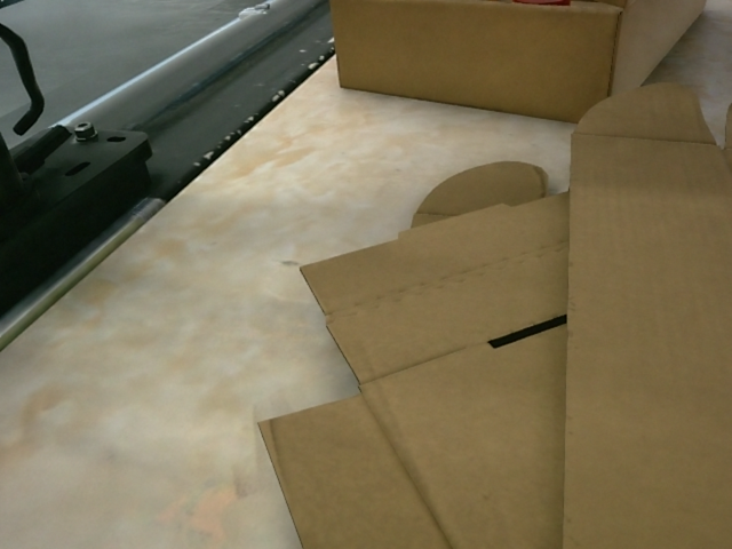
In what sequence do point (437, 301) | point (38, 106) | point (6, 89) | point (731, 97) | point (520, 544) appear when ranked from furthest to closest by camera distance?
1. point (6, 89)
2. point (731, 97)
3. point (38, 106)
4. point (437, 301)
5. point (520, 544)

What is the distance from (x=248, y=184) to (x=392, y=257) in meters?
0.14

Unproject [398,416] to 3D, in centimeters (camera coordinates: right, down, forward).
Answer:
(0.9, 3.7, 16.5)

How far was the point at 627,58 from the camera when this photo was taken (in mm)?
349

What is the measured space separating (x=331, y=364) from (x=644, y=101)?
7.80 inches

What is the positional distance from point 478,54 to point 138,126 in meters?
0.21

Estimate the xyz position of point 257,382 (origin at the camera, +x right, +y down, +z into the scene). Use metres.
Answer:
(-0.036, 0.036, 0.213)

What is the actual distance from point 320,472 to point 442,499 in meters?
0.03

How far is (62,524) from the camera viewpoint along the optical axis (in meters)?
0.17

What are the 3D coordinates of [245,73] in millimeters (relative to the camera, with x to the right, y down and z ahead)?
(-91, -152, 479)

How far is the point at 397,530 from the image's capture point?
13.7cm

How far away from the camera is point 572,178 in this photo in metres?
0.25

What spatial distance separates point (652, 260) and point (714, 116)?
0.20 m

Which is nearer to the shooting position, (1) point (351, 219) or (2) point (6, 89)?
(1) point (351, 219)

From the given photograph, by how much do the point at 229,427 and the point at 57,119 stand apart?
0.32 meters

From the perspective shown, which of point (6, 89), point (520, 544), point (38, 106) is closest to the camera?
point (520, 544)

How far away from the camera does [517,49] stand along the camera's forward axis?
35.3 centimetres

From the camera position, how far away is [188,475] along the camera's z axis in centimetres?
18.5

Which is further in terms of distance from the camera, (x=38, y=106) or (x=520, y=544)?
(x=38, y=106)

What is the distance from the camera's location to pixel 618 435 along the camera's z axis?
148 millimetres

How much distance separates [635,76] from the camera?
0.38 meters

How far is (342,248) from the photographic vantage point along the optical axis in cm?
27.6

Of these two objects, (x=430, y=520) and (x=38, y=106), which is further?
(x=38, y=106)
